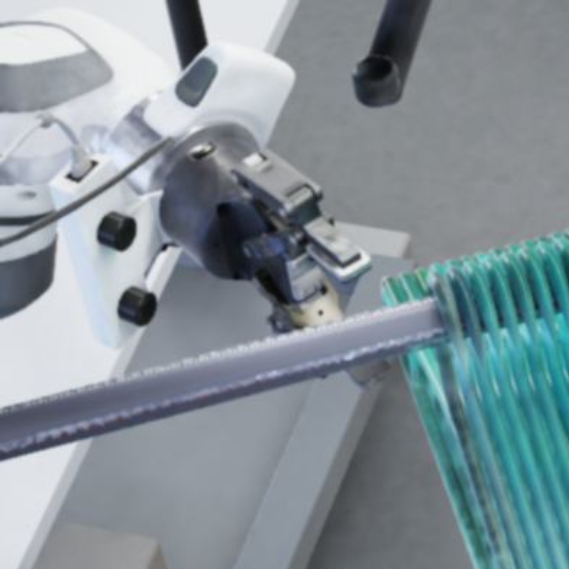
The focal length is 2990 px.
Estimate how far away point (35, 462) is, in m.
2.557
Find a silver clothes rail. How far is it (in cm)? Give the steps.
Location: (365, 340)
Endpoints: (212, 352), (226, 402)
Span in pixels = √((226 - 212)² + (402 - 352)²) = 52 px
Real span ≈ 2.5 cm
Distance from the camera = focal length × real span / span in pixels = 2990 × 2.5 / 52 = 143.8 cm
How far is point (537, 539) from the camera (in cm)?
152.9
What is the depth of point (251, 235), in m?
1.778
